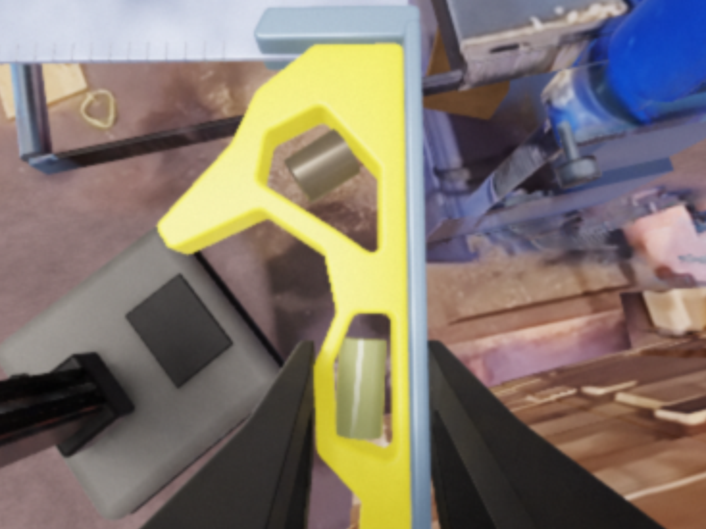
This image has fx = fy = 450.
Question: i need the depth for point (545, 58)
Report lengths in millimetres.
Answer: around 421 mm

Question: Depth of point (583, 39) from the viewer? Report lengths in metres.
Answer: around 0.402 m

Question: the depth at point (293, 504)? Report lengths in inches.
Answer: around 3.4 in

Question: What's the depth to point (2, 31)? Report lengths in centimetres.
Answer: around 11.6 cm

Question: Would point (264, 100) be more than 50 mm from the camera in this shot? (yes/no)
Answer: yes

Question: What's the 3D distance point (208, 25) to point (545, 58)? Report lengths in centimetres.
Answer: around 39.5 cm

